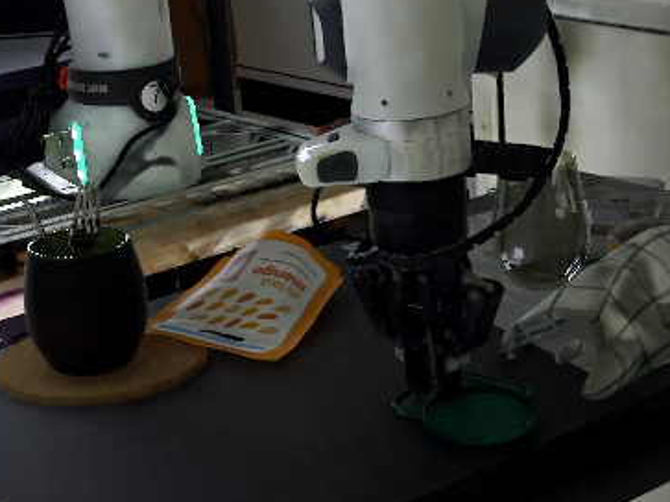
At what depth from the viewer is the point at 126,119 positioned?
75.52 inches

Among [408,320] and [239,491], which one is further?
[408,320]

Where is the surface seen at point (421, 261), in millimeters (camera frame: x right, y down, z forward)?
(63, 7, 1287)

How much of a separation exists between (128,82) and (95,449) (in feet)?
2.054

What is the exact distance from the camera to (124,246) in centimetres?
147.5

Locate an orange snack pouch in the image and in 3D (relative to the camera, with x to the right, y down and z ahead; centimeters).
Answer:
(257, 301), at (-6.9, 4.5, 159.0)

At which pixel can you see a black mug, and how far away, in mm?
(107,320), 1462 mm

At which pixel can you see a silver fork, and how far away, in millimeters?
[78,246], 1444 millimeters

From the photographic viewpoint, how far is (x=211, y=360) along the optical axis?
5.041 feet

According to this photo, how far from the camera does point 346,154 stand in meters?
1.300

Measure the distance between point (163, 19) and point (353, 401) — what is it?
64.6 cm

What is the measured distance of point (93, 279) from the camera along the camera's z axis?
1.453 meters

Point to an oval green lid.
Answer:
(497,418)

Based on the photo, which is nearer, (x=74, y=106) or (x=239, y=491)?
(x=239, y=491)

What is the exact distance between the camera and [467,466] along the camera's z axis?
1302 millimetres

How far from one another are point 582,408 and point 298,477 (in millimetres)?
238

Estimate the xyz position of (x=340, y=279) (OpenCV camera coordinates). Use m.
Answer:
(0.005, 0.027, 1.652)

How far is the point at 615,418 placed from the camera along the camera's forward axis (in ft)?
4.524

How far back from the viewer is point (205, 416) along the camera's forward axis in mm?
1422

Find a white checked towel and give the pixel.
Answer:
(635, 288)

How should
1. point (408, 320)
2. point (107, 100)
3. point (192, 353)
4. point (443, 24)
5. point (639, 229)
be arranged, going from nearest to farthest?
point (443, 24)
point (408, 320)
point (192, 353)
point (639, 229)
point (107, 100)

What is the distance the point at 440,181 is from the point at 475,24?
0.442 ft
